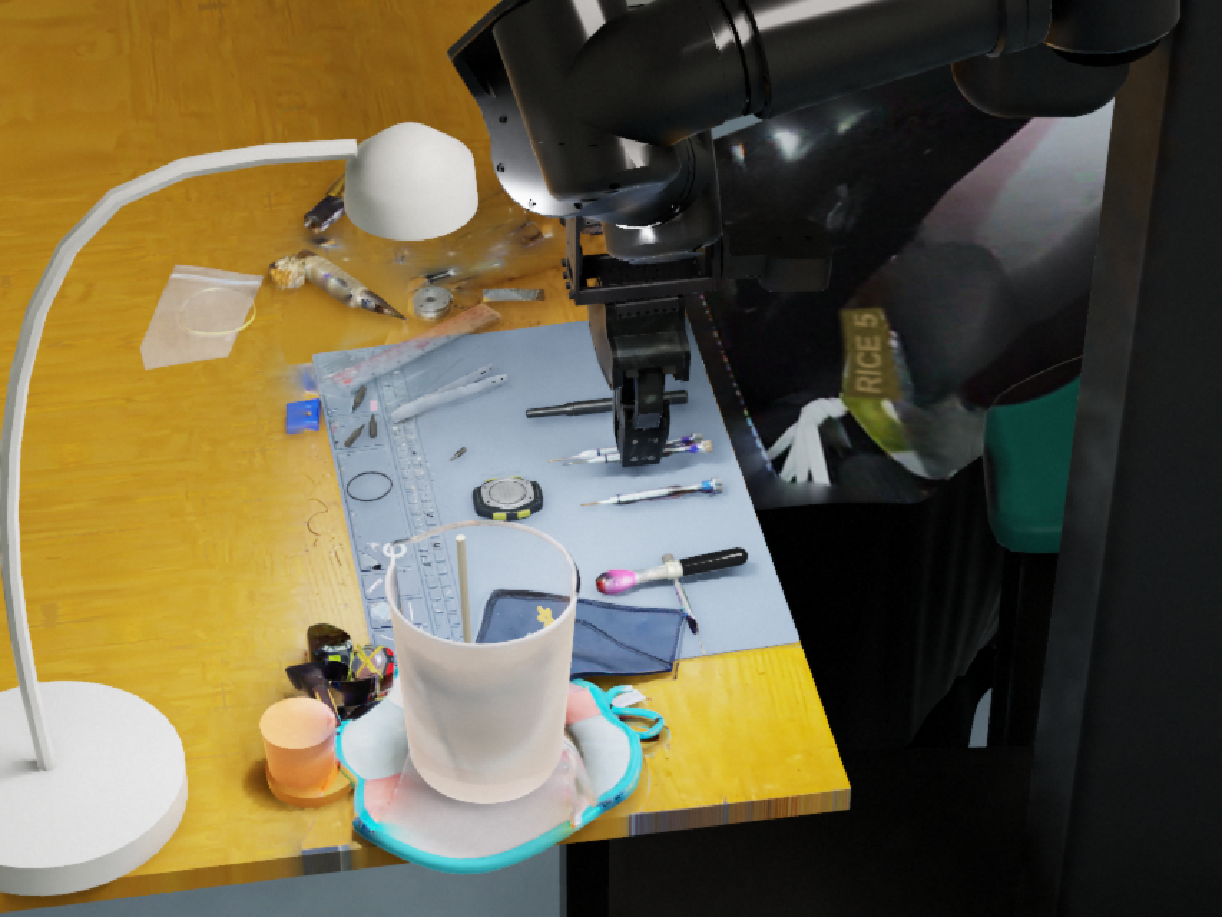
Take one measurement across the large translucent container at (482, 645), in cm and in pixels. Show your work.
True size ≈ 17.7 cm
Endpoints: (482, 520), (482, 803)
Size in pixels = 803 - 520 = 283 px
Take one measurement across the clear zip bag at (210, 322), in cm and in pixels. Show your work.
True size ≈ 7.1 cm
Endpoints: (153, 314), (243, 328)
Size in pixels = √((243 - 153)² + (328 - 314)²) = 91 px
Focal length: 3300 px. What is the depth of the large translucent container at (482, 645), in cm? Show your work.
Distance from the camera = focal length · true size / size in pixels = 3300 · 17.7 / 283 = 206.4 cm
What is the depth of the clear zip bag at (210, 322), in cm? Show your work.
Distance from the camera = focal length · true size / size in pixels = 3300 · 7.1 / 91 = 257.5 cm
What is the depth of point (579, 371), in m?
2.442
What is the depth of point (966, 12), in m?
1.803
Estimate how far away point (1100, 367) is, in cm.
233.5
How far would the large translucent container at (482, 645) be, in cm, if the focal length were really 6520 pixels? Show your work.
Distance from the camera = focal length · true size / size in pixels = 6520 · 17.7 / 283 = 407.8 cm
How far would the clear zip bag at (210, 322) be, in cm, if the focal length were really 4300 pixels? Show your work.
Distance from the camera = focal length · true size / size in pixels = 4300 · 7.1 / 91 = 335.5 cm
